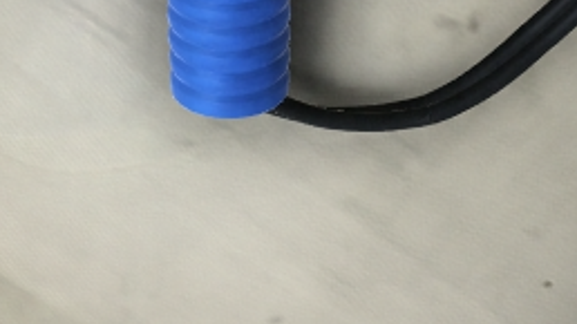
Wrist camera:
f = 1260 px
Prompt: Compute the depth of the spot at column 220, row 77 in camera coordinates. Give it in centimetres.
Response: 16.7 centimetres.

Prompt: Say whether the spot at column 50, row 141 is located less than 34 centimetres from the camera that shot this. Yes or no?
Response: Yes.

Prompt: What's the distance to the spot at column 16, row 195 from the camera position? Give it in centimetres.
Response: 19.8 centimetres.

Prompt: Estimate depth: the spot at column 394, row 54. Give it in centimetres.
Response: 18.4 centimetres.

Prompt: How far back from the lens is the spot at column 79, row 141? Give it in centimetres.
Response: 19.3 centimetres.

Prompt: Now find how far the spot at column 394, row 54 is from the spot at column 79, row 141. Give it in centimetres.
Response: 5.0 centimetres.

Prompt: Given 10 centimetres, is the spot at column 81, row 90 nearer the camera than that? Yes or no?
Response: No.

